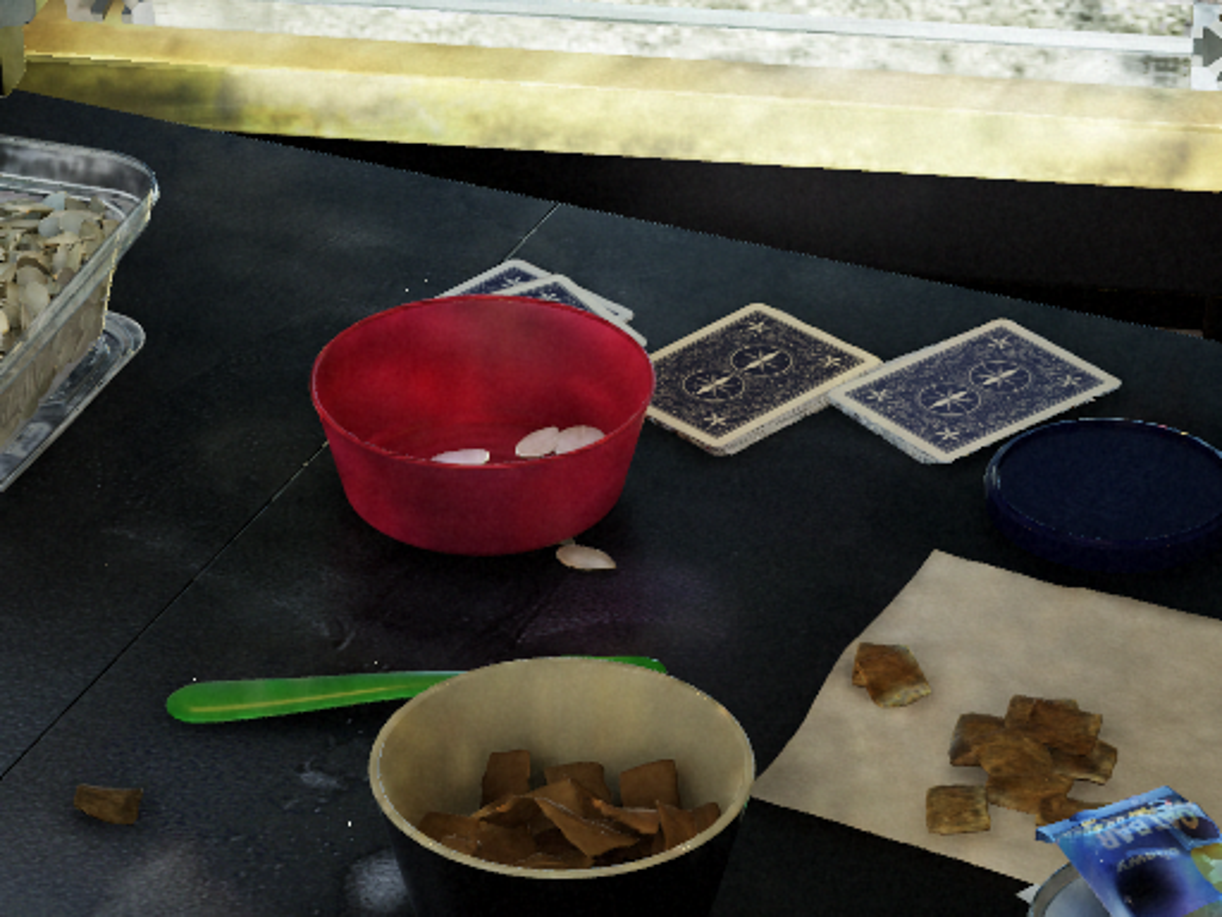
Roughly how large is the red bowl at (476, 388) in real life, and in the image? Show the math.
Real size ≈ 10.8 cm
Edge pixels: (322, 425), (642, 425)
Size in pixels = 642 − 322 = 320 px
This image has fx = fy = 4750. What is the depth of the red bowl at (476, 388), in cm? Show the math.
Depth = focal length × real size ÷ size in pixels = 4750 × 10.8 ÷ 320 = 160.3 cm
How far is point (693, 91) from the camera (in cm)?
195.0
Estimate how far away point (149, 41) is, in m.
1.988
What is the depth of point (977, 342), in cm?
173.8
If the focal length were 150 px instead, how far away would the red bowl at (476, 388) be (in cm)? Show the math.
Depth = focal length × real size ÷ size in pixels = 150 × 10.8 ÷ 320 = 5.1 cm
